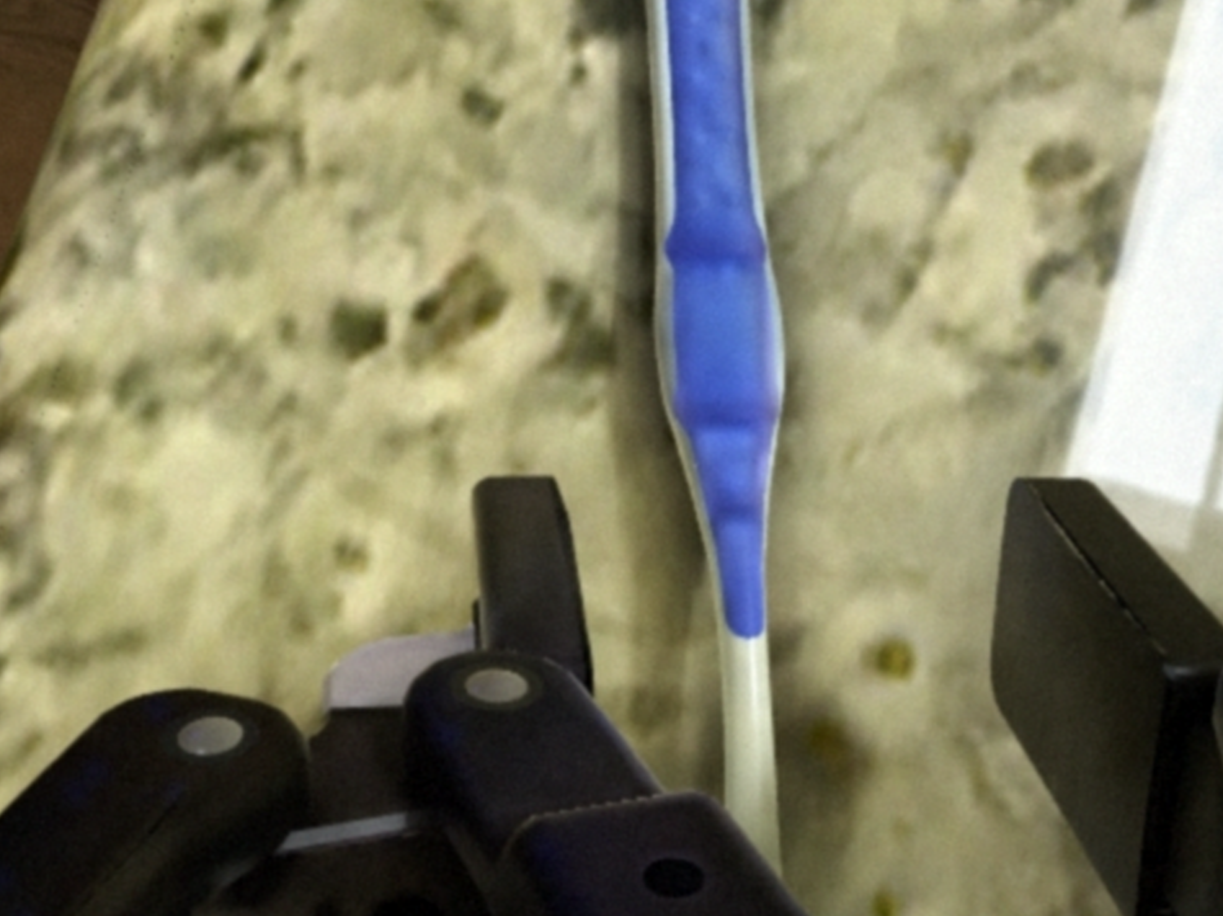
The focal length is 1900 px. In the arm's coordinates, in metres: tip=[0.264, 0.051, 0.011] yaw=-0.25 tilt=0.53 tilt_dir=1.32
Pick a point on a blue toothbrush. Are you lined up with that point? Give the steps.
Blue toothbrush: pixel (700, 303)
Spot straight below the gripper: (743, 587)
Gap right in the picture ≈ -0.002 m
Gap up in the picture ≈ 0.029 m
Picture right, in the arm's axes = (cos(yaw), sin(yaw)) = (cos(-0.25), sin(-0.25)) = (0.969, -0.247)
Picture up, in the arm's axes = (-sin(yaw), cos(yaw)) = (0.247, 0.969)
Move = gap right · picture right + gap up · picture up = -0.002 · (0.969, -0.247) + 0.029 · (0.247, 0.969) = (0.005, 0.029) m
Goal = tip + move = (0.264, 0.051) + (0.005, 0.029) = (0.269, 0.080) m
Length of the move = √(0.005² + 0.029²) = 0.029 m
Lined up (within 0.02 m)? 0.029 ≥ 0.02, so no
